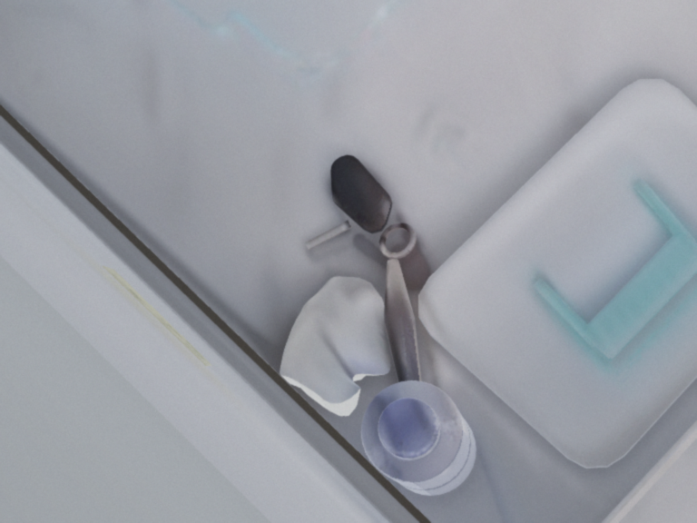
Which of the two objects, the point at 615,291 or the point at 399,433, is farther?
the point at 615,291

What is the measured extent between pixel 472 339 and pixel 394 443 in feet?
0.709

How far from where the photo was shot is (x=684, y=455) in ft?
5.449

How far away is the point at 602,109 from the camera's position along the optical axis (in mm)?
1743

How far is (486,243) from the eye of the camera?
1.735 meters

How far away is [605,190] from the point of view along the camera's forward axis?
1731 mm

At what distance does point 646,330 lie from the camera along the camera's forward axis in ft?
5.622

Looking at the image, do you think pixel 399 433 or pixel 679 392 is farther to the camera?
pixel 679 392

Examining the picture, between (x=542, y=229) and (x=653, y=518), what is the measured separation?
22.1cm

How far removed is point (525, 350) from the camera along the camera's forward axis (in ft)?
5.645

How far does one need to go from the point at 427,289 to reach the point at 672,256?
0.569 feet

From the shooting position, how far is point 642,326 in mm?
1709

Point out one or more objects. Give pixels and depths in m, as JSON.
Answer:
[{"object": "white lid", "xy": [589, 267], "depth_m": 1.724}, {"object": "translucent water bottle", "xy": [421, 475], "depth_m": 1.547}, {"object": "white crumpled cloth", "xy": [333, 317], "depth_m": 1.730}]

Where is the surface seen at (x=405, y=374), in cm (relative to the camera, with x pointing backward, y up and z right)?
(-172.0, -7.9, 4.0)

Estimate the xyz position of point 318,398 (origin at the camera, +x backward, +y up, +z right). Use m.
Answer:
(-1.701, -0.095, -0.021)

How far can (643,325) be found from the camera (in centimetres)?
170.9

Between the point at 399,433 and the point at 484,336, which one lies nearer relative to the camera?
the point at 399,433

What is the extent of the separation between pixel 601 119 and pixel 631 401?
0.662ft
